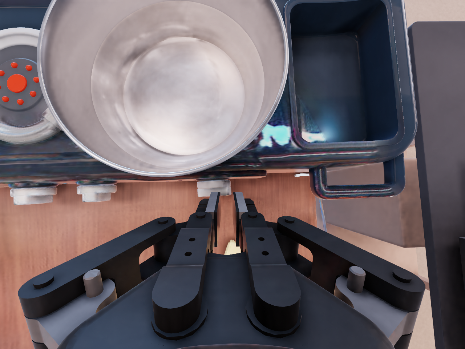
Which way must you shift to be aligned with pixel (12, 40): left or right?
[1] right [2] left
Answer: 2
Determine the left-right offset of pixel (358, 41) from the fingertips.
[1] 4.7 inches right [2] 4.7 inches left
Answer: 1
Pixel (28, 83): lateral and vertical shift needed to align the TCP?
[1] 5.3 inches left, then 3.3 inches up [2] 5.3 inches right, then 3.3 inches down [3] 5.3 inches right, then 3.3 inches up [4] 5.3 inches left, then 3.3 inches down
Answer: 1
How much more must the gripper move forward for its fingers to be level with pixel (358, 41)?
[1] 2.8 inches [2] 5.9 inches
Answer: 1
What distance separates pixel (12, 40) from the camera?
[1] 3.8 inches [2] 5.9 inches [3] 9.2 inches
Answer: 2
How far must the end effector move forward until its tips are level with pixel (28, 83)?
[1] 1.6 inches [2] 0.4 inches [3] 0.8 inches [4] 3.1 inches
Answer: 3
